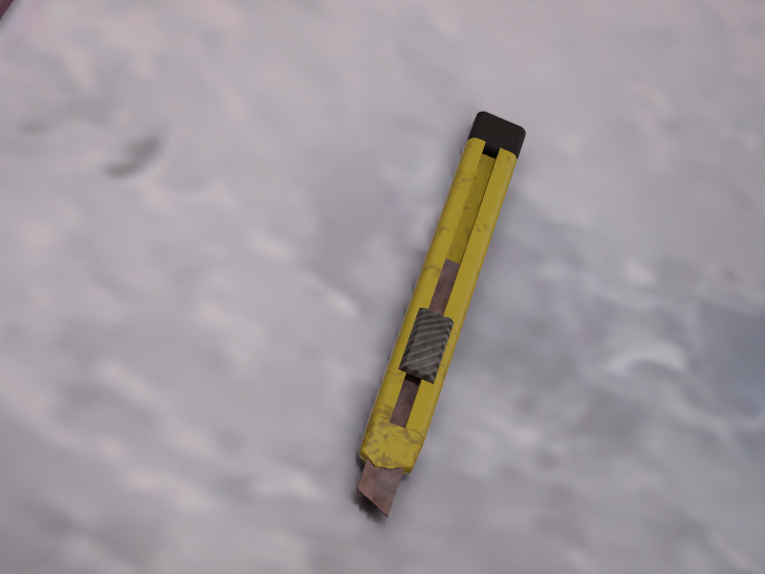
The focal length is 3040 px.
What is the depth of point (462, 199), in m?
0.755
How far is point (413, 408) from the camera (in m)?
0.704
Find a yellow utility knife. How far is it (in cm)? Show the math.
Pixel: (486, 178)
Edge pixels: (408, 304), (463, 323)
Apparent size = √((463 - 408)² + (323 - 304)²) = 58 px
Actual size ≈ 1.4 cm
Depth = focal length × actual size / apparent size = 3040 × 1.4 / 58 = 73.4 cm
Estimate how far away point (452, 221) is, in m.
0.748
